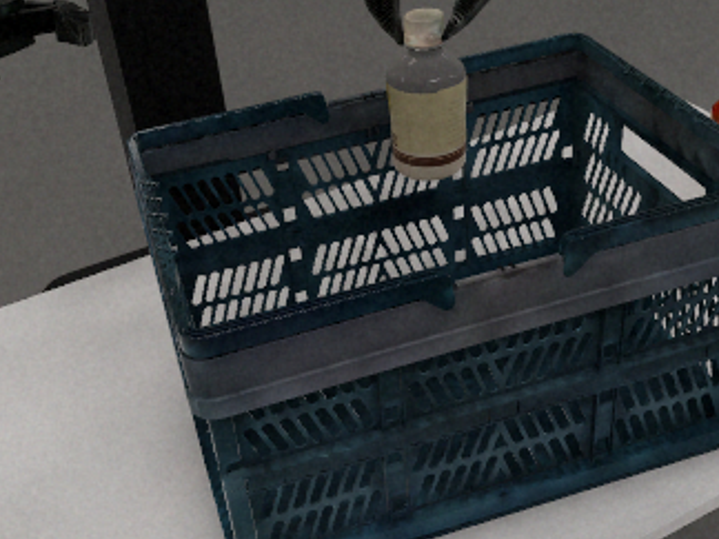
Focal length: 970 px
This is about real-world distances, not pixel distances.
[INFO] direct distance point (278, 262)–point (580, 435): 434 mm
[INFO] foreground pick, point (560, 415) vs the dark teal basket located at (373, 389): The dark teal basket located at (373, 389)
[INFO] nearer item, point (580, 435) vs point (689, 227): Point (689, 227)
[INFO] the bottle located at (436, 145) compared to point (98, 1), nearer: The bottle located at (436, 145)
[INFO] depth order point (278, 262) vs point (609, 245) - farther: Point (278, 262)
